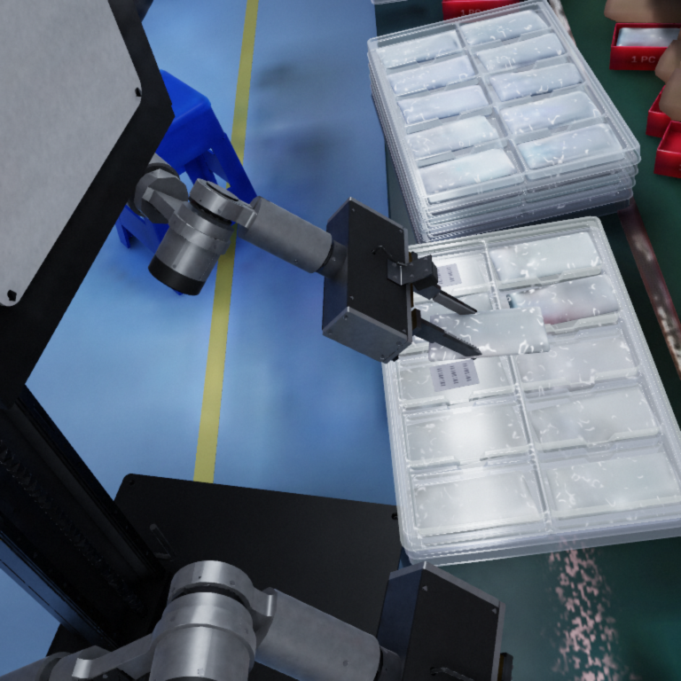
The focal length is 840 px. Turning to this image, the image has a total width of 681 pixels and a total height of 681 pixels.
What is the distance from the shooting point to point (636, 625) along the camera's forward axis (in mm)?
804

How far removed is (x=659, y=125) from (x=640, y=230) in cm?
20.5

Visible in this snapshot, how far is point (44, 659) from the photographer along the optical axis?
1.671 ft

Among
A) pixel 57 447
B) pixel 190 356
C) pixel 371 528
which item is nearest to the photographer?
pixel 57 447

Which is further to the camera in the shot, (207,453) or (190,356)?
(190,356)

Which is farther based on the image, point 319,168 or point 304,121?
point 304,121

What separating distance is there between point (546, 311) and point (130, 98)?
0.57m

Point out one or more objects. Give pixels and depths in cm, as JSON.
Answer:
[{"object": "silvery rectangular pack", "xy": [567, 296], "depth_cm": 100.2}]

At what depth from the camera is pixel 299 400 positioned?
192.3 cm

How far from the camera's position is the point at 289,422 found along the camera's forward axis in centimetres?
188.8

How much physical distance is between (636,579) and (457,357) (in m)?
0.28

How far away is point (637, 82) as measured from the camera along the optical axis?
4.391 feet

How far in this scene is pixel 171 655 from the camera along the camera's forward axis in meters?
0.45

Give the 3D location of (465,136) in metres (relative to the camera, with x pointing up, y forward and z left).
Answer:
(0.283, 1.166, -0.174)

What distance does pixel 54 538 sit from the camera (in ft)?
3.42

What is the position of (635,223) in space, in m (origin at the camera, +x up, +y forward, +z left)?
(0.159, 1.139, -0.399)

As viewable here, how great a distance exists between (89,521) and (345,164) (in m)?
1.57

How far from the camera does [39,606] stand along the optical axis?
1700 mm
